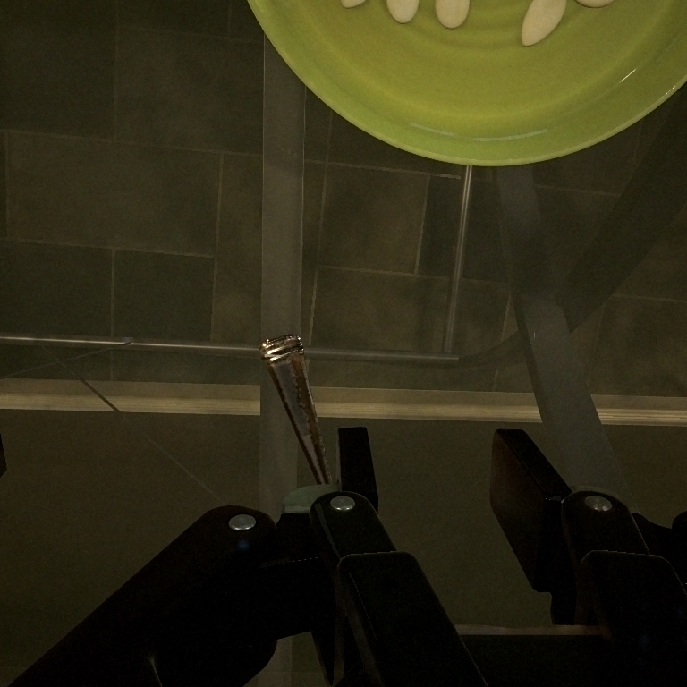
Q1. So how far is the spot at [240, 575] from the silver spoon at [284, 350]?
A1. 162 mm

Q2. I want to know how far the spot at [538, 567] is from the pumpkin seed at [536, 23].
A2. 190 mm

Q3. I need to know if the pumpkin seed at [536, 23] is closer than 500 mm to the camera.
A3. yes

Q4. I need to know: is the spot at [357, 656] nearer the camera than the silver spoon at [284, 350] is?
A4. yes

Q5. Looking at this photo, what's the depth of the spot at [567, 532]?
A5. 118 mm

Q6. What's the distance from my viewpoint to the spot at [240, 575]?
A6. 108 mm

